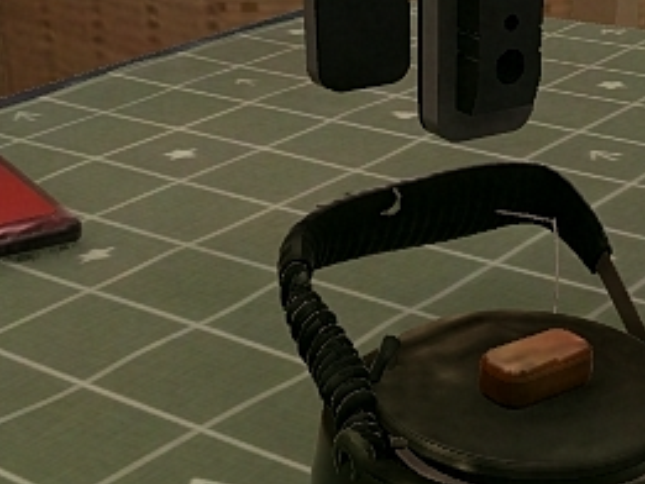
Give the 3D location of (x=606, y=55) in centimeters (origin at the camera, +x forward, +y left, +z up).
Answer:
(75.2, -14.8, 9.7)

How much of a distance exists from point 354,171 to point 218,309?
14.3 centimetres

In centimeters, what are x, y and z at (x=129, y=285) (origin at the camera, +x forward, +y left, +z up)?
(48.4, 6.4, -1.5)

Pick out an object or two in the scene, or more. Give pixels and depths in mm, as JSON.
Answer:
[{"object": "black kettle lid", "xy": [601, 386], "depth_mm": 262}]

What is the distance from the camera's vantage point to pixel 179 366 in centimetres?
42.5

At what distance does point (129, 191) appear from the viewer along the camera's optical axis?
22.59 inches

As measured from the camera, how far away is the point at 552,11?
1.052m

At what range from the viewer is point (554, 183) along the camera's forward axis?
30.6 cm

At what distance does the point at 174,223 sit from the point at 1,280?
74 mm

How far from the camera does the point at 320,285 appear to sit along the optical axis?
47.9 centimetres

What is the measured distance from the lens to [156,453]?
378mm

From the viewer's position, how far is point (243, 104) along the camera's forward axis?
2.247 feet

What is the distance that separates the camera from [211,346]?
1.435 feet

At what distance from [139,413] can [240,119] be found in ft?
0.929
